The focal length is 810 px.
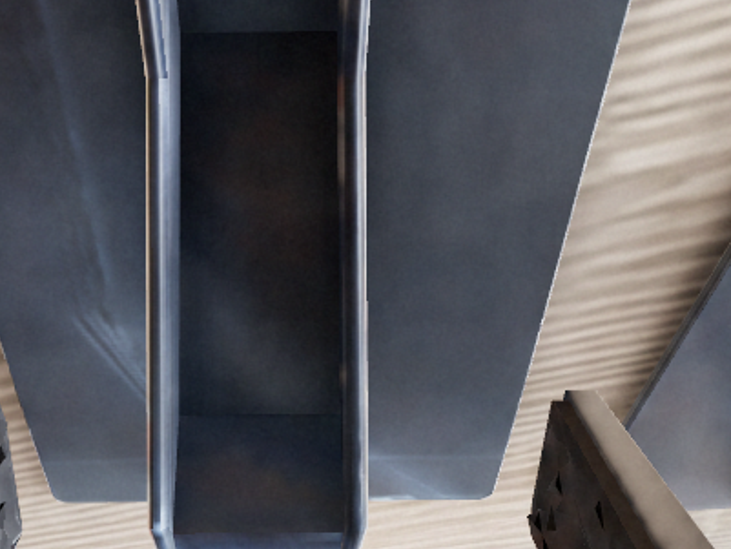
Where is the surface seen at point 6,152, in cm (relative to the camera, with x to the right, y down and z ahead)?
(-5.9, -2.0, 12.8)

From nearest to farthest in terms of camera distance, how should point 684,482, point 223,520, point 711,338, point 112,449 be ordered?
point 223,520
point 711,338
point 112,449
point 684,482

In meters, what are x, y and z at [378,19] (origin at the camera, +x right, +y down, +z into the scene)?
(0.002, -0.036, 0.118)

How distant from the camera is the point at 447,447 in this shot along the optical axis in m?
0.201

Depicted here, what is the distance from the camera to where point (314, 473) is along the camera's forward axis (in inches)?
4.22

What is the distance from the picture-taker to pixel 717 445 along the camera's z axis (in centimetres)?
20.4

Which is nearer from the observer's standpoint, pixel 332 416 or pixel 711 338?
pixel 332 416

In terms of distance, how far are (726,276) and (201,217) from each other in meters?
0.101

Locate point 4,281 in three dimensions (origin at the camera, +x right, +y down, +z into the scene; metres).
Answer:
(-0.069, 0.001, 0.149)

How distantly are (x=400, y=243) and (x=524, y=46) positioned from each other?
4.2 cm

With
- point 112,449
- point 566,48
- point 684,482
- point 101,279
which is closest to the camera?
point 566,48

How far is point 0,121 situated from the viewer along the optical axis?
12.4 centimetres

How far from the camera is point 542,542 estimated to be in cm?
10.8

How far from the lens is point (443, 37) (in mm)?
121

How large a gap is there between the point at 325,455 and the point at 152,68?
5.6 centimetres

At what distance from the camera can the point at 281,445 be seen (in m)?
0.109

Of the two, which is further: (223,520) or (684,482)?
(684,482)

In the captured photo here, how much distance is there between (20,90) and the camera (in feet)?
0.396

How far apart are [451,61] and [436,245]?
0.038m

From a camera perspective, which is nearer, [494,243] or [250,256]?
[250,256]

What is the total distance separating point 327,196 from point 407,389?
7.7cm

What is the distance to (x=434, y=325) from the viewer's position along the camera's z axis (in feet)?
0.548

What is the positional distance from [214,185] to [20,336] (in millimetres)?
72
